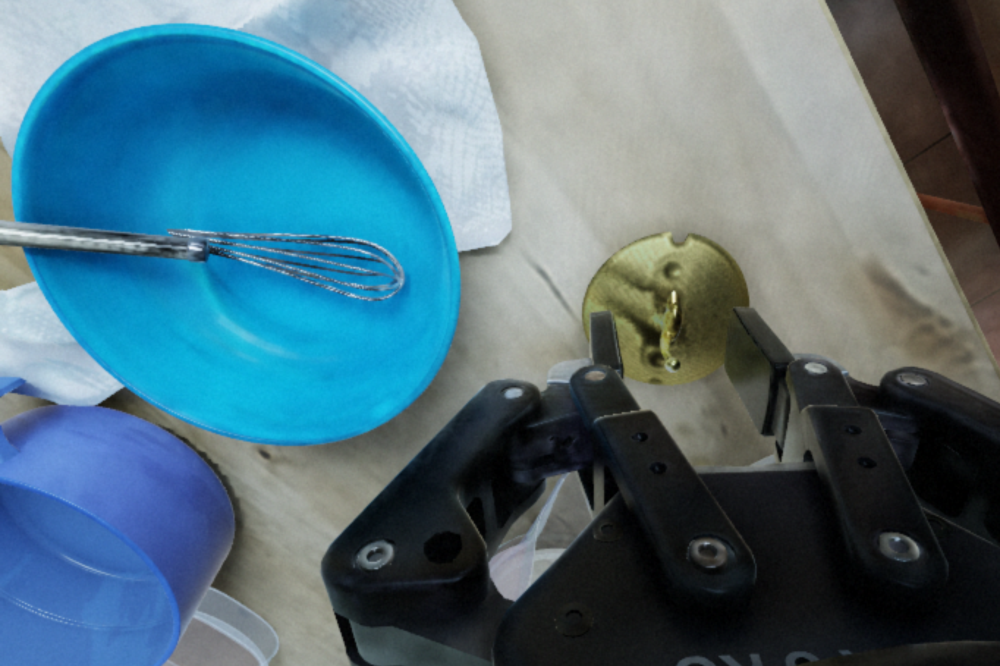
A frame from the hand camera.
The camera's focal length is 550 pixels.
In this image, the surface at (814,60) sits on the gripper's right.
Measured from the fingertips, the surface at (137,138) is 16.6 cm away.
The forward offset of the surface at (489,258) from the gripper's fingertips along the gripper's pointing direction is 2.8 cm.
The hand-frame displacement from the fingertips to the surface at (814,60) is 4.1 cm right, 7.8 cm up and 2.8 cm forward.
